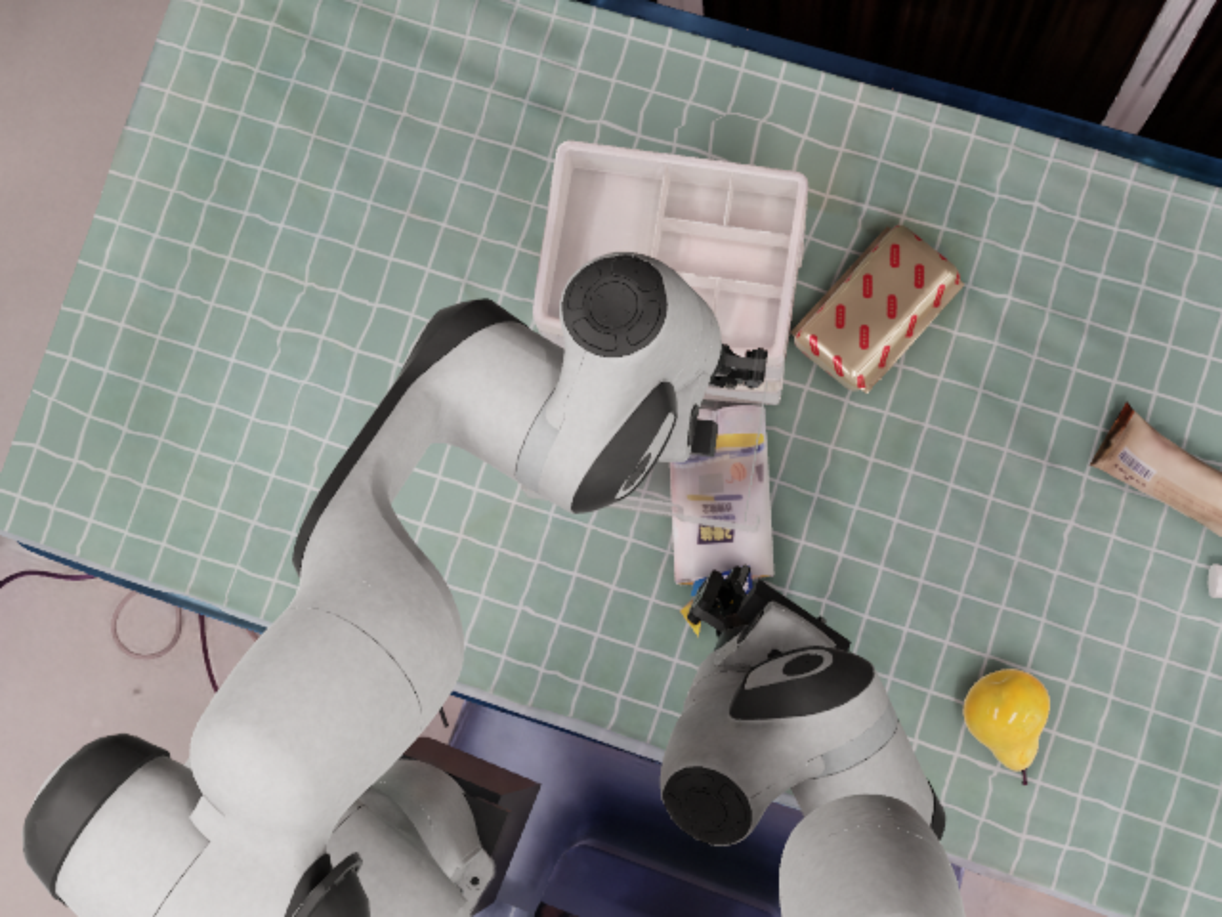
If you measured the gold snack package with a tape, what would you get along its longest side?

0.15 m.

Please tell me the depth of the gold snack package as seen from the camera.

1.75 m.

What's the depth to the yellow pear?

1.68 m.

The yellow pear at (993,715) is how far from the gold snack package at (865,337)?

0.37 m.

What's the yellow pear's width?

0.08 m.

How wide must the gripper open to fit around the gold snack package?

0.10 m.

